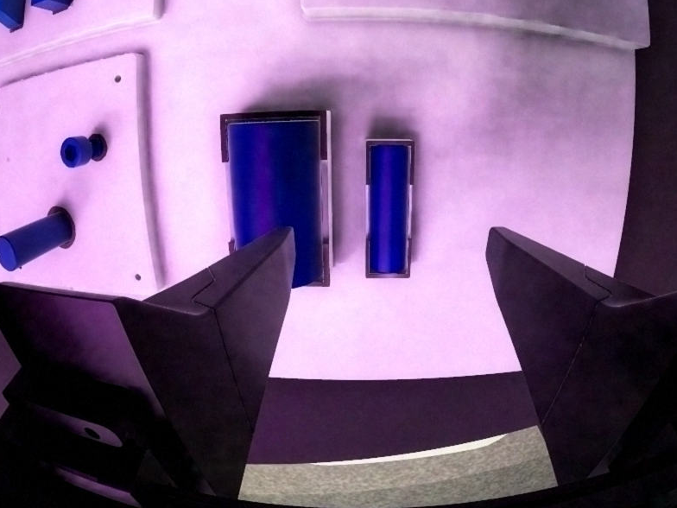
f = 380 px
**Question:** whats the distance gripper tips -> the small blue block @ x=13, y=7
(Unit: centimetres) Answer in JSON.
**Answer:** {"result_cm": 21.4}

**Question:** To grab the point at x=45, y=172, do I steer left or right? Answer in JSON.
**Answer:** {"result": "left"}

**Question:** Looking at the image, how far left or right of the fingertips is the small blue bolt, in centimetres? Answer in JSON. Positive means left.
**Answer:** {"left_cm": 12.1}

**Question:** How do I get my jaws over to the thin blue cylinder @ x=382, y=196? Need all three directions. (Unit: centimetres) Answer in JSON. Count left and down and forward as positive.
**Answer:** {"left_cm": 0.1, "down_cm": -0.1, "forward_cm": 3.5}

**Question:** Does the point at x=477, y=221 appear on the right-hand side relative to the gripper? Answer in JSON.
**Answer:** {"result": true}

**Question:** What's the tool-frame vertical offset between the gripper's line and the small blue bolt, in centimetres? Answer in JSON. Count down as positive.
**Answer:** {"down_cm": -2.7}

